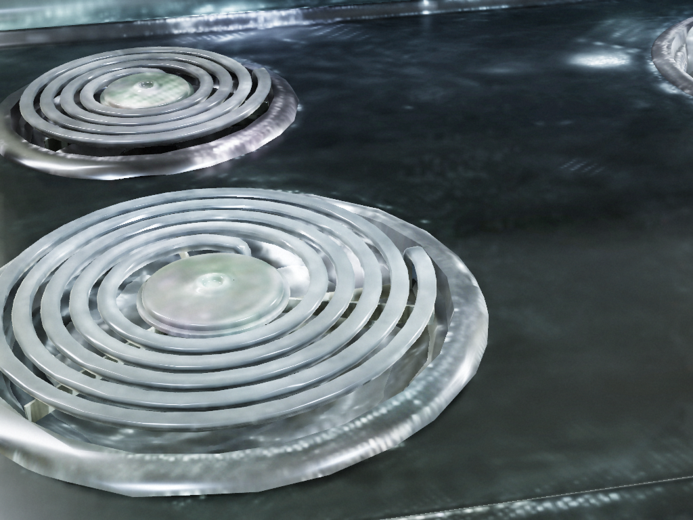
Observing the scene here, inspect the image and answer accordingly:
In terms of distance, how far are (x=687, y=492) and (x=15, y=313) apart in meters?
0.27

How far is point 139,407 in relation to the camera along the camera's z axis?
41.0 centimetres

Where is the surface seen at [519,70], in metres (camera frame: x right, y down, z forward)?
(0.113, -0.124, 0.720)

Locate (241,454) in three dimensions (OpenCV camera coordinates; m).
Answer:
(-0.037, 0.069, 0.389)

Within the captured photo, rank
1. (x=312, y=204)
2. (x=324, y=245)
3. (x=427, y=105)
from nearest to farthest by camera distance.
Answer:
(x=324, y=245) < (x=312, y=204) < (x=427, y=105)

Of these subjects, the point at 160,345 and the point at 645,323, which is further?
the point at 645,323

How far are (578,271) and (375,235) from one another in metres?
0.09

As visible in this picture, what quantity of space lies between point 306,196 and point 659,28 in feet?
1.15

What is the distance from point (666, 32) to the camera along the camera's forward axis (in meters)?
0.77

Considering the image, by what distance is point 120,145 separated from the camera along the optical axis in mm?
611

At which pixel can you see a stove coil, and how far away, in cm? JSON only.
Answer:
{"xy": [224, 367], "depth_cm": 42.6}

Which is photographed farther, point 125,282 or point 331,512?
point 125,282

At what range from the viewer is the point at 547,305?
480 mm

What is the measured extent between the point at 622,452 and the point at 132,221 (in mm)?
256

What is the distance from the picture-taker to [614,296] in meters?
0.48

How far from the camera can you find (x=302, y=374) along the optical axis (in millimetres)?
418

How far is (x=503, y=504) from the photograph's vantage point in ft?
1.19

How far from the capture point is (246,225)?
520mm
